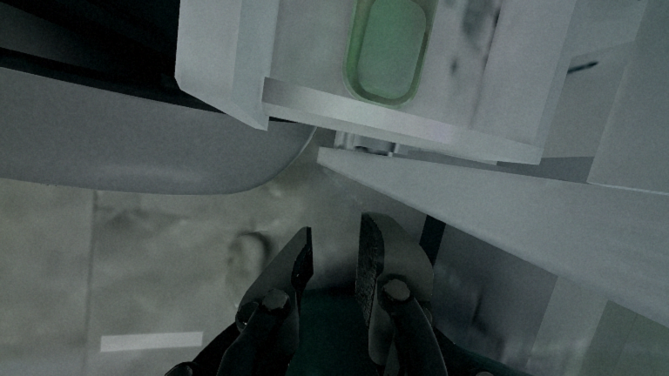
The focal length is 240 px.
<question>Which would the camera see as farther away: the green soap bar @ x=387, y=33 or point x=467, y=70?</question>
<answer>point x=467, y=70</answer>
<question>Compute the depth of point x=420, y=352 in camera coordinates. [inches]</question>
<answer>roughly 2.4 inches</answer>
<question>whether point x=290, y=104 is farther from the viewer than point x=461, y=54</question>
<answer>no</answer>
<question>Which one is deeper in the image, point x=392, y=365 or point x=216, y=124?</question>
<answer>point x=216, y=124</answer>
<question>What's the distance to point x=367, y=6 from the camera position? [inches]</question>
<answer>roughly 8.7 inches</answer>
